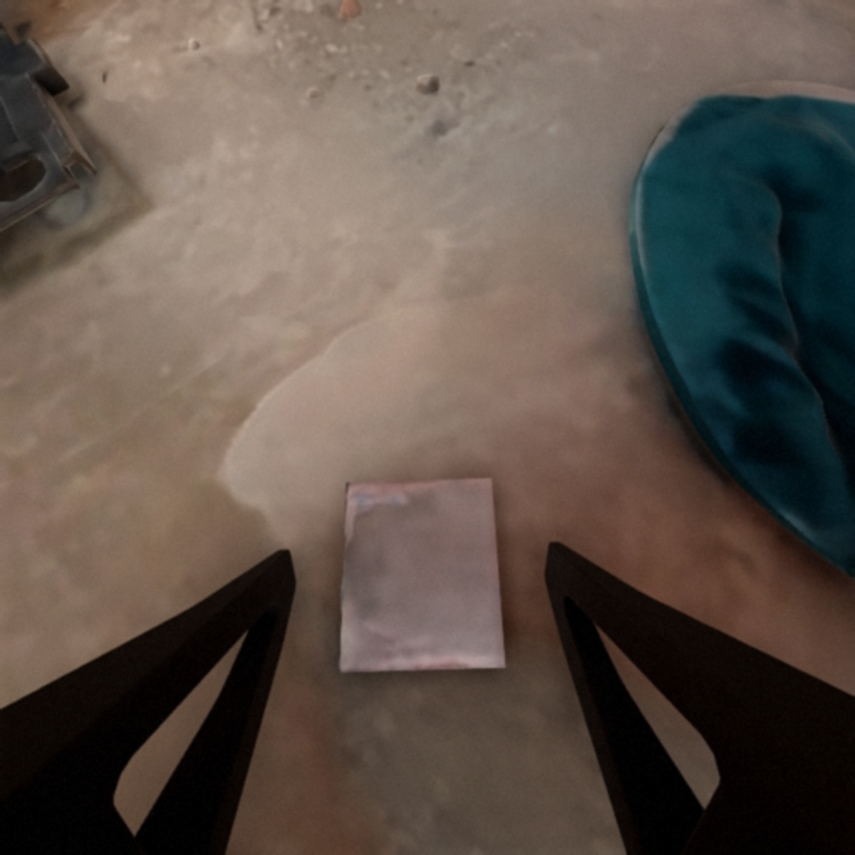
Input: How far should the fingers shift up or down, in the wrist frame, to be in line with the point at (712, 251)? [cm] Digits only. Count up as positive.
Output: 8.6
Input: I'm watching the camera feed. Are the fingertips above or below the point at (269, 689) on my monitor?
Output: above
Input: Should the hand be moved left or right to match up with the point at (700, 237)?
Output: right
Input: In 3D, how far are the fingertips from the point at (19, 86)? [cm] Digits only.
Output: 24.6
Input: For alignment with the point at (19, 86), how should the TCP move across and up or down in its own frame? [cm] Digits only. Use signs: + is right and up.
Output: -16.2, 15.0
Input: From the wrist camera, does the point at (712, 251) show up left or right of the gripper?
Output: right
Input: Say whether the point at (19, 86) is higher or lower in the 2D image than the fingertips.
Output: higher
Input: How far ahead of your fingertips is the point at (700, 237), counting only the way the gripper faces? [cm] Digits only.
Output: 5.4
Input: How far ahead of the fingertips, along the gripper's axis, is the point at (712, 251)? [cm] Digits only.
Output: 4.7
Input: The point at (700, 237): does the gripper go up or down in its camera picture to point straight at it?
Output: up
